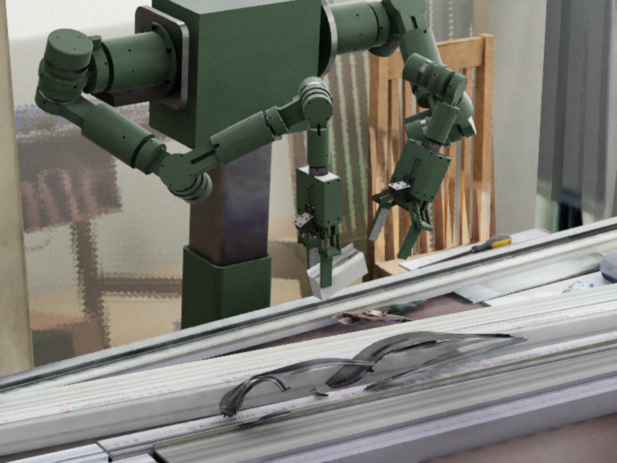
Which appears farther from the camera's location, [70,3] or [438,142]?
[70,3]

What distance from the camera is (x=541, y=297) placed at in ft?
15.788

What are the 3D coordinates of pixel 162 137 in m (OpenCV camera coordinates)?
(-0.360, -0.231, 5.694)

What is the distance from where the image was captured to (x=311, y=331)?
4594 mm

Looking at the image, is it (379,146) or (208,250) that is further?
(379,146)

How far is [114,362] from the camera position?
4373mm

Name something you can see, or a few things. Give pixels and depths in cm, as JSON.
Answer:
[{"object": "tin snips", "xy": [346, 316], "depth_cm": 460.0}, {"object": "profile offcut", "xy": [353, 260], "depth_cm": 445.6}, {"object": "flat sheet", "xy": [472, 292], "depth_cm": 481.1}]

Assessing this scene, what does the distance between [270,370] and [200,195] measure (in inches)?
16.12

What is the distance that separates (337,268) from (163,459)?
2.172 ft

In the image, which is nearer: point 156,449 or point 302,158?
point 156,449

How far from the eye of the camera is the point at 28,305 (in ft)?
18.224

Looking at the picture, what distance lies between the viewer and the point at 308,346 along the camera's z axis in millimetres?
4405

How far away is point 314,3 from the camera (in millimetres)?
4683

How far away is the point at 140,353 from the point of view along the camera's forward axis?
4398 millimetres

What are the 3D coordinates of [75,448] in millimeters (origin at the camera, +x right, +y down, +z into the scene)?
(-398, 371, 3950)

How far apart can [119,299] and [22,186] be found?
0.405 metres

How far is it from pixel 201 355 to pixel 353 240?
170.6 cm

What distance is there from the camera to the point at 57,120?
5512mm
